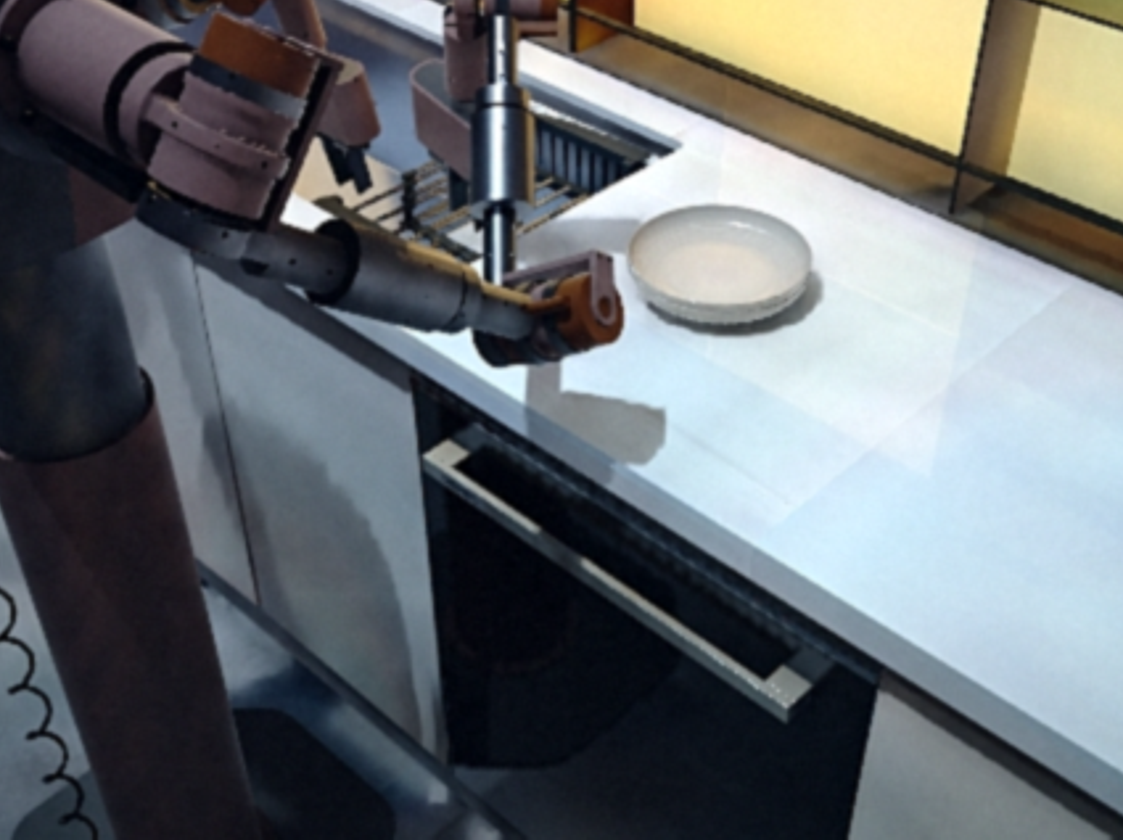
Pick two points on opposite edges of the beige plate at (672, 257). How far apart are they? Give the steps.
Real size ≈ 18.9 cm
Edges: (629, 257), (810, 257)
Size in pixels = 810 - 629 = 181 px
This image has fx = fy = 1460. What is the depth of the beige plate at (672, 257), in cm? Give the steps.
Distance = focal length × real size / size in pixels = 1460 × 18.9 / 181 = 152.5 cm
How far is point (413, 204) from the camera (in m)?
1.828
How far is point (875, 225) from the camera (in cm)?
163.4
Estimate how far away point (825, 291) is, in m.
1.534
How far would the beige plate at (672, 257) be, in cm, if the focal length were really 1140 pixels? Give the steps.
Distance = focal length × real size / size in pixels = 1140 × 18.9 / 181 = 119.0 cm
